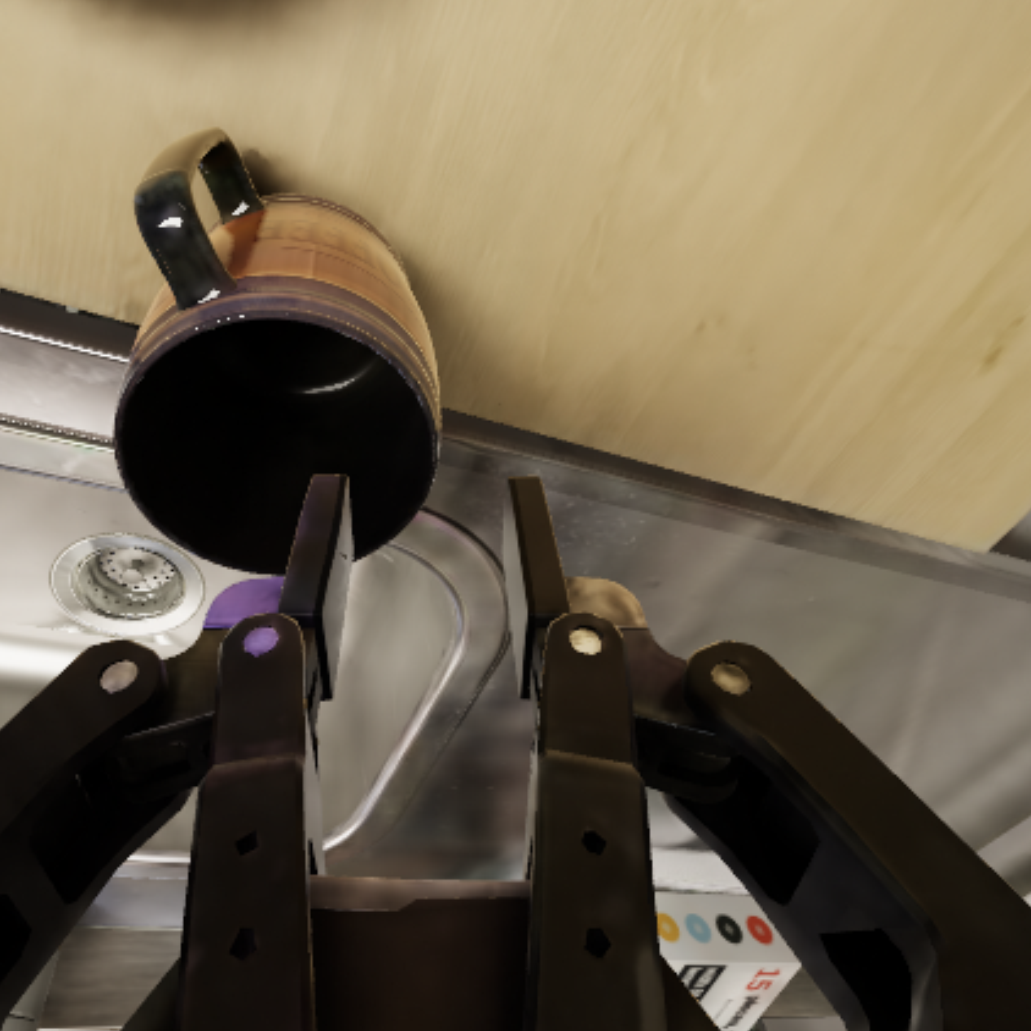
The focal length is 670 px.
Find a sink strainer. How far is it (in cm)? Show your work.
Pixel: (147, 582)
Endpoints: (129, 547), (129, 618)
Size in pixels = 618 - 547 = 71 px
Actual size ~ 6.3 cm
Depth = focal length * actual size / size in pixels = 670 * 6.3 / 71 = 59.5 cm
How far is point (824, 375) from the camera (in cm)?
31.9
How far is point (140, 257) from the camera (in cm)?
25.2
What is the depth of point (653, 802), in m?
0.543
